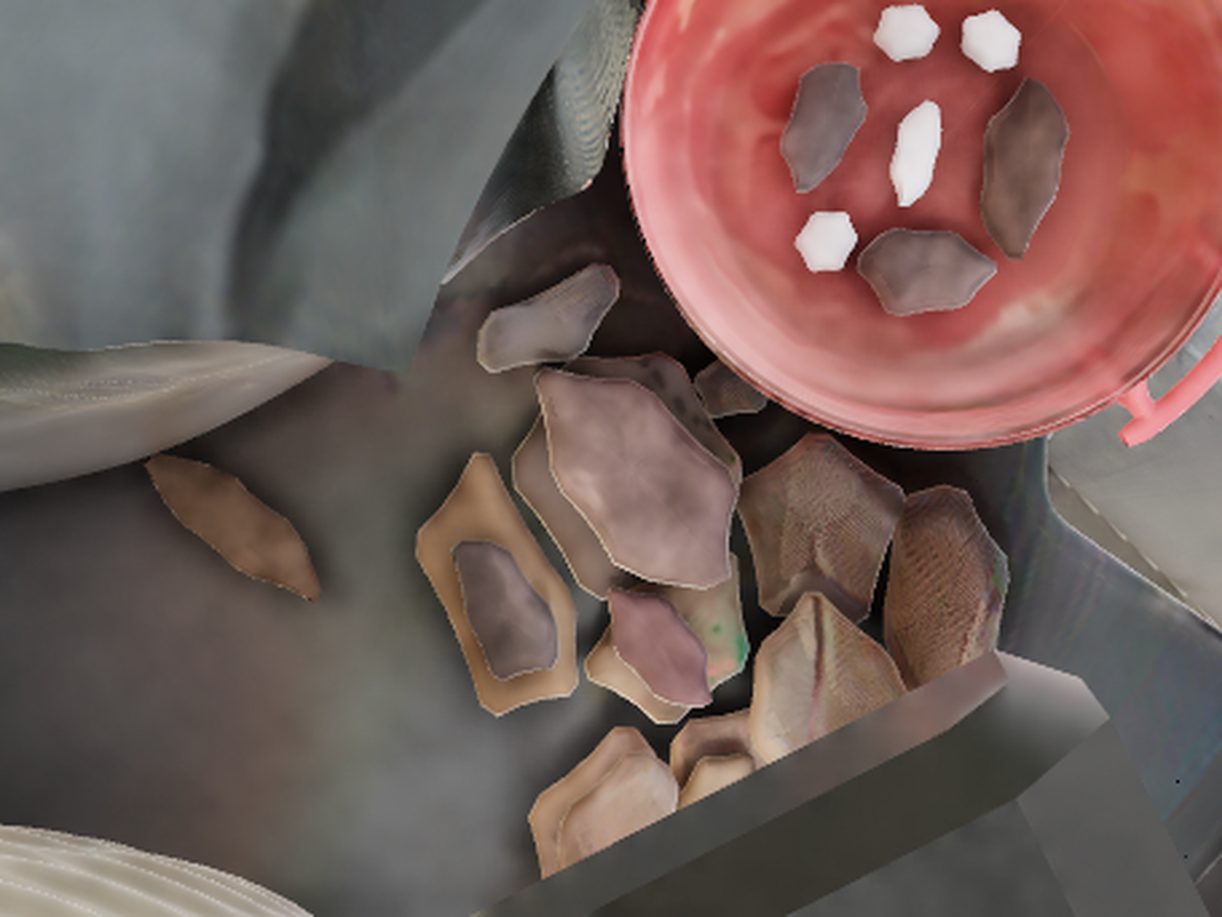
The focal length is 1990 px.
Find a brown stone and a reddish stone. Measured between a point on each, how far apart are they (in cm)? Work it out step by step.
Brown stone: at (791, 526), depth: about 45.3 cm
Reddish stone: at (676, 658), depth: about 43.8 cm
Difference across the image: about 3.7 cm
Depth difference = 45.3 - 43.8 = 1.5 cm
Straight-line distance = sqrt(difference across the image^2 + depth difference^2) = sqrt(3.7^2 + 1.5^2) = 4.0 cm
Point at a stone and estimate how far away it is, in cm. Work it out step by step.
Location: (904, 256)
Edges: (858, 272), (996, 272)
Apparent size = 996 - 858 = 138 px
True size: about 3.2 cm
Depth = focal length * true size / apparent size = 1990 * 3.2 / 138 = 46.1 cm
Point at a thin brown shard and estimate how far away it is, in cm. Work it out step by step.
Location: (194, 494)
Edges: (153, 457), (321, 591)
Apparent size = sqrt((321 - 153)^2 + (591 - 457)^2) = 215 px
True size: about 4.8 cm
Depth = focal length * true size / apparent size = 1990 * 4.8 / 215 = 44.4 cm
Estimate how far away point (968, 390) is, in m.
0.46
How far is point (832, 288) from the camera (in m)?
0.47
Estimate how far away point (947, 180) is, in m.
0.48
